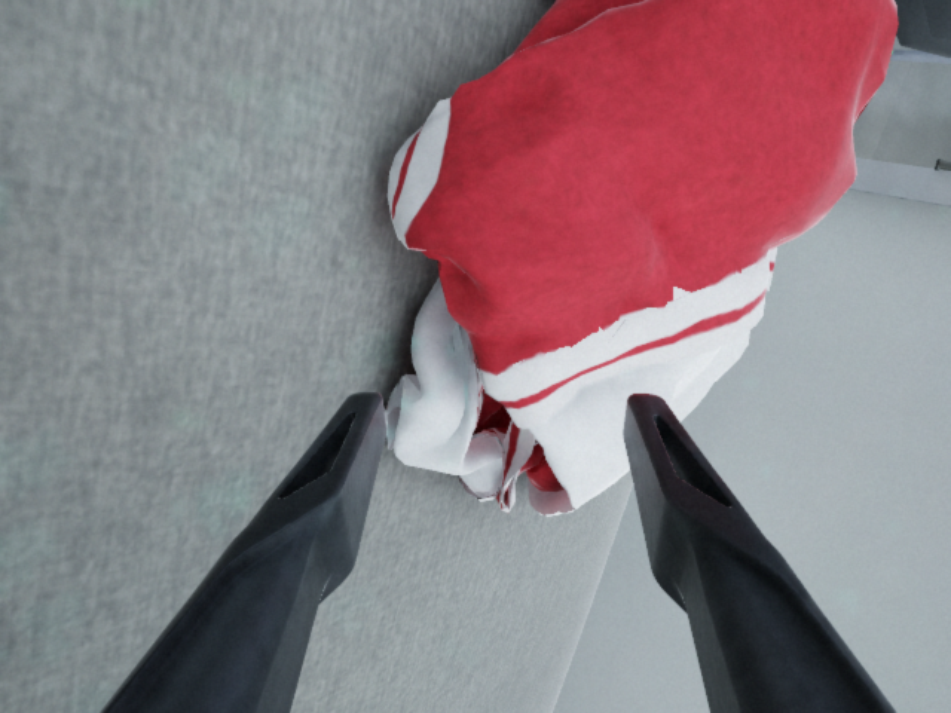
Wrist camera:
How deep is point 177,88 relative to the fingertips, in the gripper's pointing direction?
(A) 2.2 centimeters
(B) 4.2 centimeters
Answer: (B) 4.2 centimeters
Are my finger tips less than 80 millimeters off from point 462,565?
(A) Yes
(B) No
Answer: (B) No
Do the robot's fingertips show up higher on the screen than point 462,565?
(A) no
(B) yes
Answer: (B) yes
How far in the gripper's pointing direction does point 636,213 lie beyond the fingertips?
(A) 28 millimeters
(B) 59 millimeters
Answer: (B) 59 millimeters
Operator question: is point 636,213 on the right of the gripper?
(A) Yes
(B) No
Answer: (A) Yes
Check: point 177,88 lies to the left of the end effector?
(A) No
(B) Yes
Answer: (B) Yes
